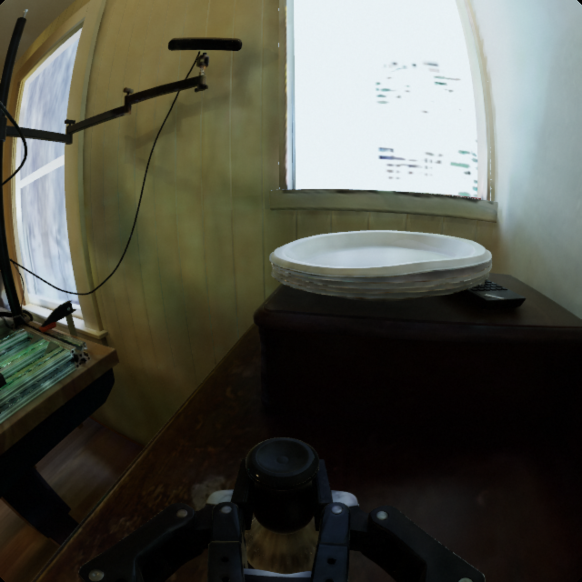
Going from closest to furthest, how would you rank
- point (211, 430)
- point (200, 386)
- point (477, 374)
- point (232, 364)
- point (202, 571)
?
point (202, 571) → point (477, 374) → point (211, 430) → point (200, 386) → point (232, 364)

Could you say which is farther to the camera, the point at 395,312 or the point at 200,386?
the point at 200,386

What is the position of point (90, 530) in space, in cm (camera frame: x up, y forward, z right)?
(-19.0, 12.3, -15.9)

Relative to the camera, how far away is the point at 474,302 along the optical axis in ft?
0.83

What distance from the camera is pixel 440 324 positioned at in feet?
0.73

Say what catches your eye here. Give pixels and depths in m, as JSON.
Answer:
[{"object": "paper plate", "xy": [352, 264], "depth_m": 0.328}]

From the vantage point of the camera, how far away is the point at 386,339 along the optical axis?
233 mm

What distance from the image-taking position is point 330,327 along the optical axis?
237mm

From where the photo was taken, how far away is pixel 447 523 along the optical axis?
14.1 cm

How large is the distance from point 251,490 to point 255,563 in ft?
0.22

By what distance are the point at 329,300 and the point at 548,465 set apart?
0.983 feet

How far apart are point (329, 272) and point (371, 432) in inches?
6.69

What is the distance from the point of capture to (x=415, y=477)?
0.630 ft

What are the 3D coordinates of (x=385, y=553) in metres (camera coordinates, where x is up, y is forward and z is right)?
(-0.114, 0.079, 0.041)

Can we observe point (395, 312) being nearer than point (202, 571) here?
No

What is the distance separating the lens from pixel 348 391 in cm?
25.8

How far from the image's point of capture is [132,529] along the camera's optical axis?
137 millimetres

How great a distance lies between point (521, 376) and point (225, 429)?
12.29 inches
